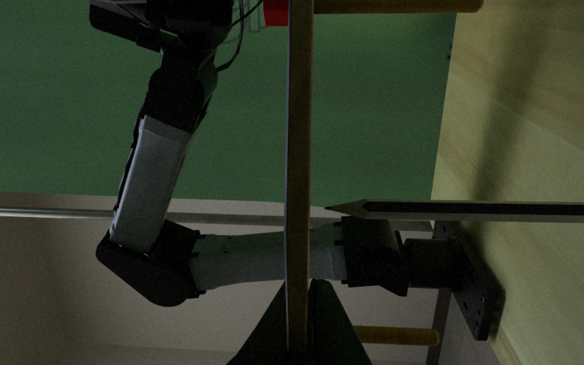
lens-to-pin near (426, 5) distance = 0.16 metres
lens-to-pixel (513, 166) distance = 0.43 metres
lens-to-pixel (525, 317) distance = 0.40 metres
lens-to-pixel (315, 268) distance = 0.53 metres
